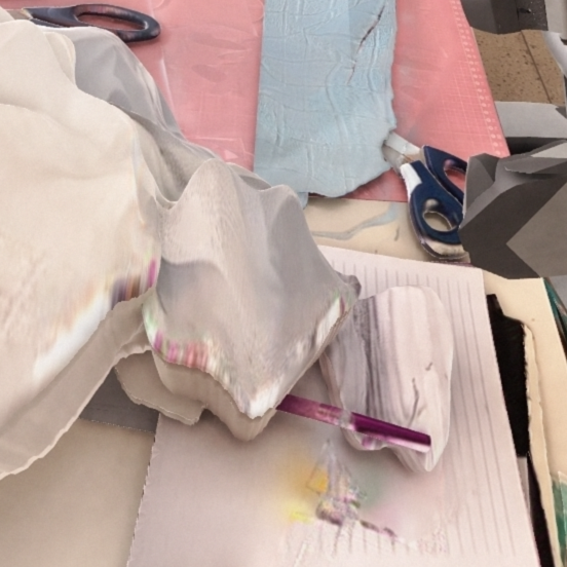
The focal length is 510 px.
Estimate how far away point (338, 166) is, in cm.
41.7
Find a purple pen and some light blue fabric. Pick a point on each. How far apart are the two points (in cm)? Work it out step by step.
Purple pen: pixel (394, 432), depth: about 26.0 cm
Light blue fabric: pixel (302, 121), depth: about 43.7 cm
Offset in the image plane: about 20.1 cm
Depth offset = 43.7 - 26.0 = 17.7 cm
Total distance = sqrt(offset in the image plane^2 + depth offset^2) = sqrt(20.1^2 + 17.7^2) = 26.8 cm
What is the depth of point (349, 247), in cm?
39.5
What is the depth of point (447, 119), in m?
0.484
